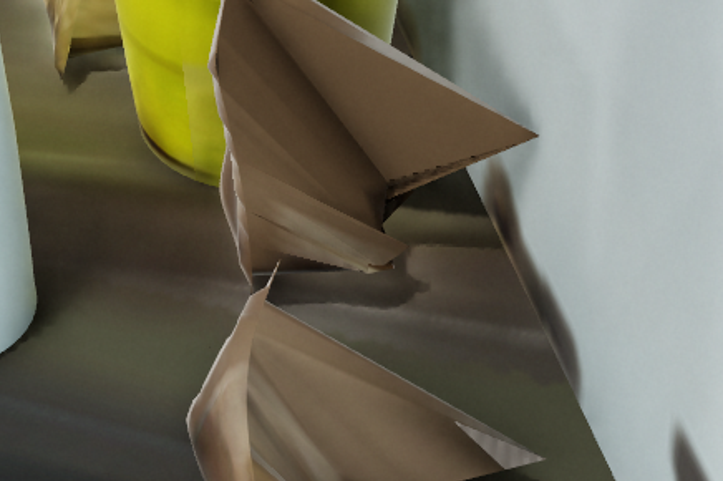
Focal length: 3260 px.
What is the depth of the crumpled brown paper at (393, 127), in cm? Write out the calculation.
Physical size ≈ 9.3 cm
Endpoints: (227, 144), (508, 116)
Size in the image = √((508 - 227)² + (144 - 116)²) = 282 px
Depth = focal length · physical size / size in the image = 3260 · 9.3 / 282 = 107.5 cm
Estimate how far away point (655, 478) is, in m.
1.016
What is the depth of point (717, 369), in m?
0.938
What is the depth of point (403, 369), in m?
1.093
